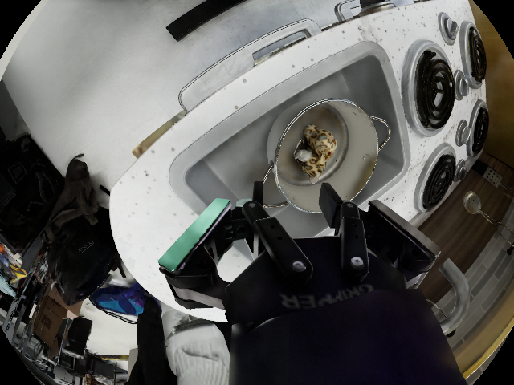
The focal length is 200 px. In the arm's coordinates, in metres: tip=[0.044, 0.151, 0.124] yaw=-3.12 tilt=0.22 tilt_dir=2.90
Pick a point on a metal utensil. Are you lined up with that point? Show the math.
Metal utensil: at (477, 207)
Where the gripper would land: (269, 159)
Gap right in the picture ≈ 0.363 m
Gap up in the picture ≈ -0.036 m
Picture right, in the arm's axes = (cos(yaw), sin(yaw)) = (cos(-3.12), sin(-3.12)) = (-1.000, -0.022)
Picture up, in the arm's axes = (-sin(yaw), cos(yaw)) = (0.022, -1.000)
Move = gap right · picture right + gap up · picture up = 0.363 · (-1.000, -0.022) + (-0.036) · (0.022, -1.000) = (-0.364, 0.028) m
Goal = tip + move = (0.044, 0.151) + (-0.364, 0.028) = (-0.320, 0.179) m
Length of the move = √((-0.364)² + 0.028²) = 0.365 m
Lined up (within 0.02 m)? 0.365 ≥ 0.02, so no
